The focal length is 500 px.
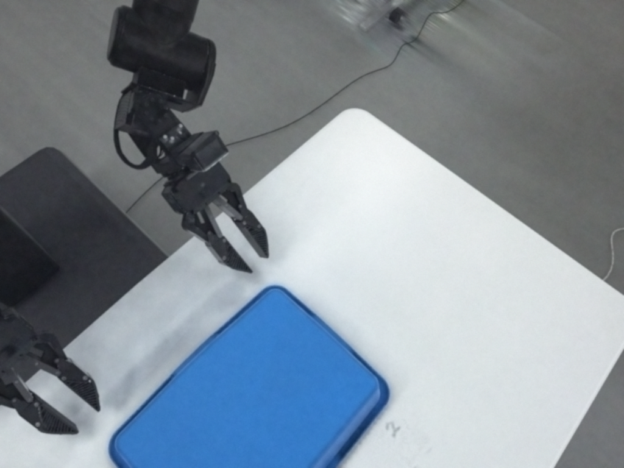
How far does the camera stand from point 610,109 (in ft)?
6.446

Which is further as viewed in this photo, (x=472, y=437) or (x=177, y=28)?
(x=472, y=437)

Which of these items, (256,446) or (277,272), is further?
(277,272)

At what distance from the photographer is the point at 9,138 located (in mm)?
1737

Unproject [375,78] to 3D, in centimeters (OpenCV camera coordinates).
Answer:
(24.5, -60.5, 196.1)

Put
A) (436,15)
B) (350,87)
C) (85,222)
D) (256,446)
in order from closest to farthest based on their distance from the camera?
(256,446) → (85,222) → (350,87) → (436,15)

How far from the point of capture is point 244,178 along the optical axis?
67.95 inches

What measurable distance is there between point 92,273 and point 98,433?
699 millimetres

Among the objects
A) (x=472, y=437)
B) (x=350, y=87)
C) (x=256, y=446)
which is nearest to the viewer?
(x=256, y=446)

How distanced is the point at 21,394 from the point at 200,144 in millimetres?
368

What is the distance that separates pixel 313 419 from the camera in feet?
2.004

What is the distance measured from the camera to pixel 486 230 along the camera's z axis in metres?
0.834

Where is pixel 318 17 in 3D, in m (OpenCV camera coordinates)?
(0.026, -0.892, 2.086)

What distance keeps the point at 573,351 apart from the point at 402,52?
61.74 inches

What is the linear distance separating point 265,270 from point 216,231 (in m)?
0.116

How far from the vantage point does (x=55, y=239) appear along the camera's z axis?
1.307 metres

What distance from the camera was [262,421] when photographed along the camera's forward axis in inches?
23.86

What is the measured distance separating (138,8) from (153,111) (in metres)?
0.129

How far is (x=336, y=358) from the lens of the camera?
64.5 cm

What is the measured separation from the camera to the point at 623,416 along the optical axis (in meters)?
1.454

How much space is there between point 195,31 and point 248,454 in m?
1.815

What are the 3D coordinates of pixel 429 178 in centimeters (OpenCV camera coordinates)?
(20.2, -9.5, 87.1)

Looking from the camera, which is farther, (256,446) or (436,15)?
(436,15)
